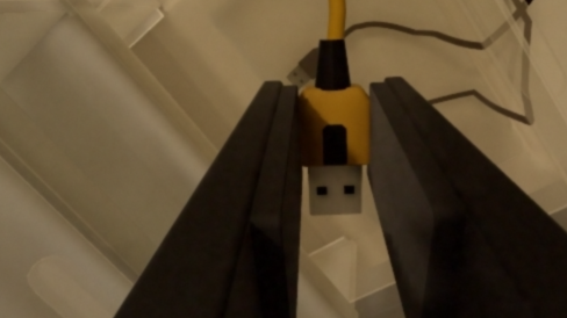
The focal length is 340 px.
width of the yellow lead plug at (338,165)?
14 millimeters
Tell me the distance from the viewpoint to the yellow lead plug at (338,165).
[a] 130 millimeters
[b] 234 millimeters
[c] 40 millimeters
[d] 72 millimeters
d
